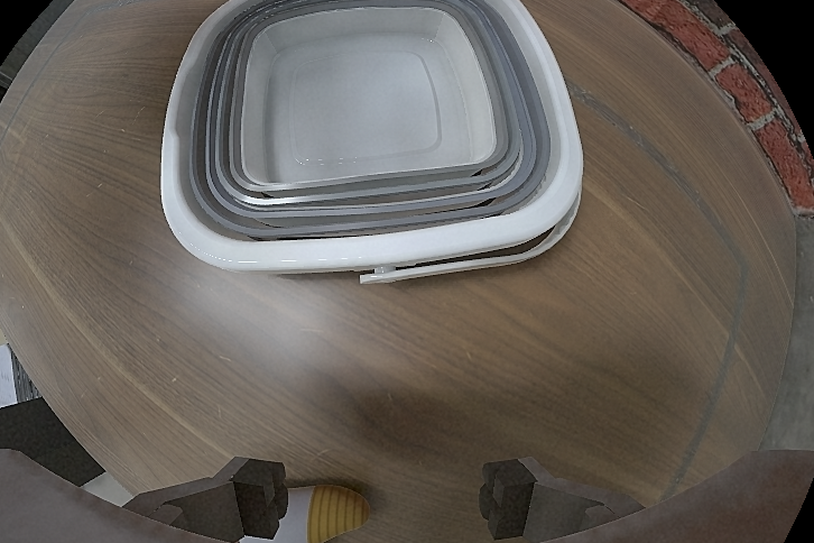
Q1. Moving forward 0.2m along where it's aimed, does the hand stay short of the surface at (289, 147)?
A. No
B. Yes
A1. A

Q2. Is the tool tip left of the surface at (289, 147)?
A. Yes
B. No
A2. B

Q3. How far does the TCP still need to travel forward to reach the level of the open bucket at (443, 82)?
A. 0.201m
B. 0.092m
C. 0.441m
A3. B

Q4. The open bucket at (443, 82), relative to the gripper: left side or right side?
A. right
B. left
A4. A

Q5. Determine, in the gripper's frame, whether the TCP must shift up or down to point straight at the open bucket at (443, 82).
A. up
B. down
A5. A

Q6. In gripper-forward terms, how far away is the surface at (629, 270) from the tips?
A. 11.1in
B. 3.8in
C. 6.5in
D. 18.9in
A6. B

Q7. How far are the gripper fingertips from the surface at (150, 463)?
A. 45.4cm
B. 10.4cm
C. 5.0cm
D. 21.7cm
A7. D

